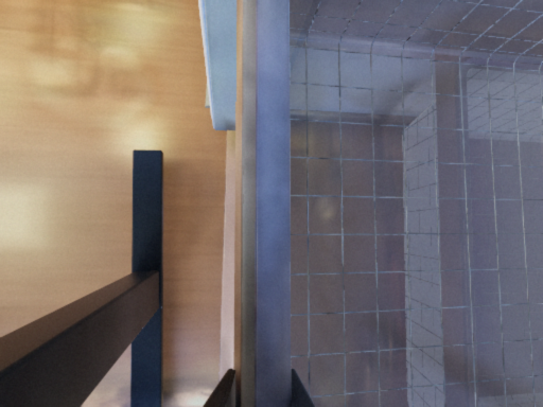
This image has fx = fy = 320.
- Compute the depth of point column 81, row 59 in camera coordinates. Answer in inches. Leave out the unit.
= 29.6
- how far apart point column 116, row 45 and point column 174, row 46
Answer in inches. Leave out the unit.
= 5.4
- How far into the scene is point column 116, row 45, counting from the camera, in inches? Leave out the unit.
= 30.2
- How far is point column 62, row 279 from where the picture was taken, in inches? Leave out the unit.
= 27.9
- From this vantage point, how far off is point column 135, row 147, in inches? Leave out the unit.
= 29.7
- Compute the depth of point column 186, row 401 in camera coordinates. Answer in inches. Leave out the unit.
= 28.6
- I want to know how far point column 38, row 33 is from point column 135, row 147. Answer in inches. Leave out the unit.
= 13.6
